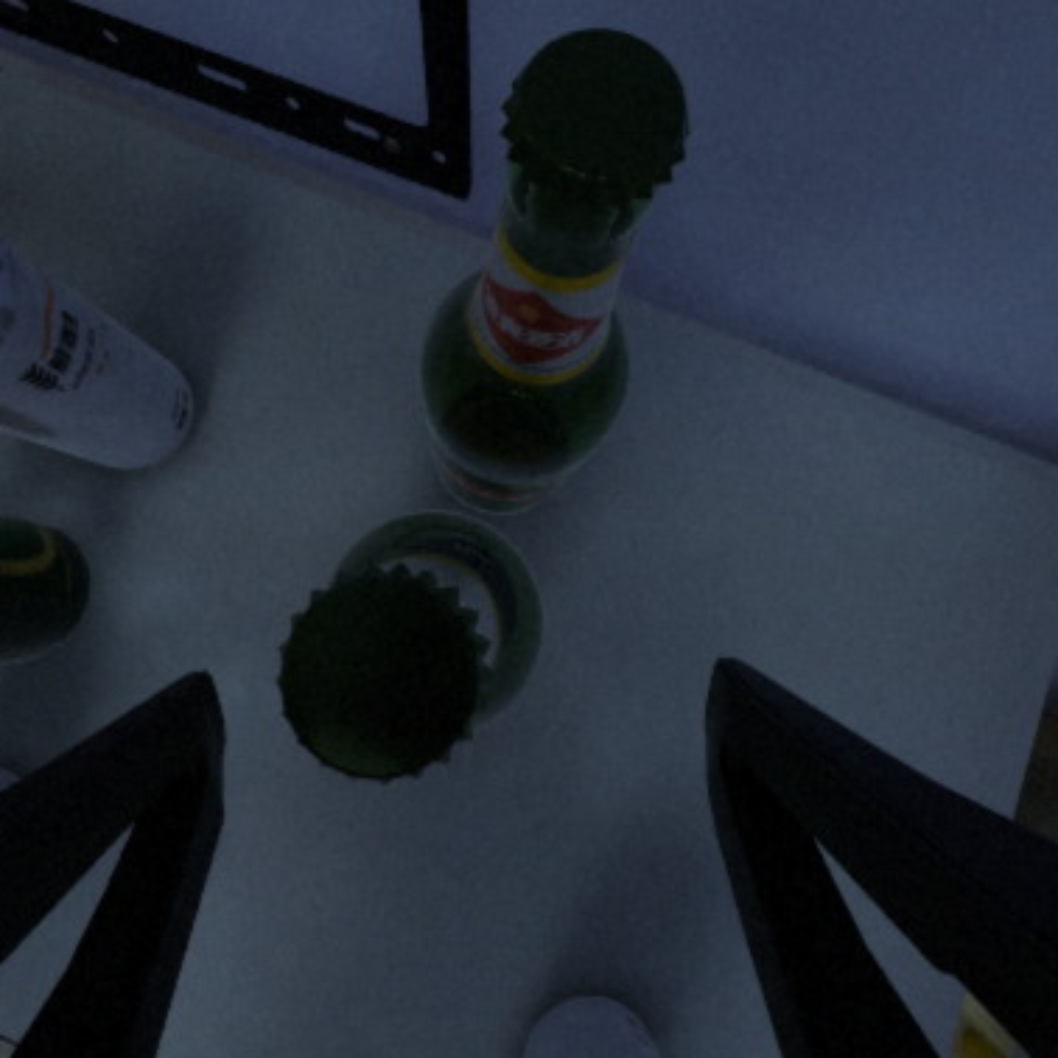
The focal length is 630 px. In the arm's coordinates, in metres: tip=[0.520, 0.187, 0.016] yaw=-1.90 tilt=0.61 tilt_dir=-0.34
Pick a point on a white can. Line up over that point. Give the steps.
White can: at (46, 356)
Going straight down, the gripper lands at: (460, 682)
Error right in the image ≈ -0.150 m
Error up in the image ≈ 0.103 m
Image right, in the arm's axes = (cos(yaw), sin(yaw)) = (cos(-1.90), sin(-1.90)) = (-0.323, -0.946)
Image up, in the arm's axes = (-sin(yaw), cos(yaw)) = (0.946, -0.323)
Move = error right × image right + error up × image up = -0.150 × (-0.323, -0.946) + 0.103 × (0.946, -0.323) = (0.146, 0.109) m
Goal = tip + move = (0.520, 0.187) + (0.146, 0.109) = (0.666, 0.296) m
Length of the move = √(0.146² + 0.109²) = 0.182 m
Lined up already (within 0.02 m)? 0.182 ≥ 0.02, so no
